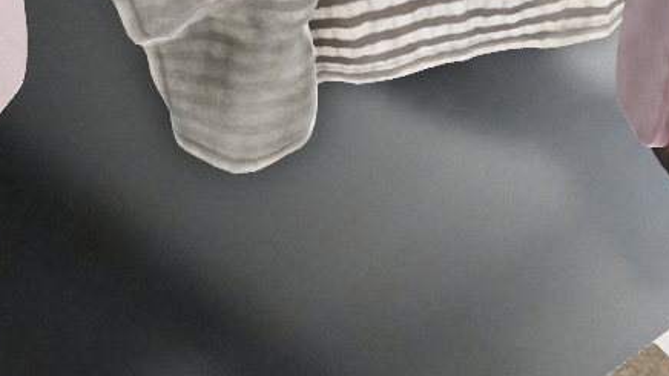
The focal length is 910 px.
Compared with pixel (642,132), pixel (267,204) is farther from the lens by 21.6 centimetres.
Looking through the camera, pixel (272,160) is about 29.9 centimetres away.
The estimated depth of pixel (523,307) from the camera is 36.5 centimetres.
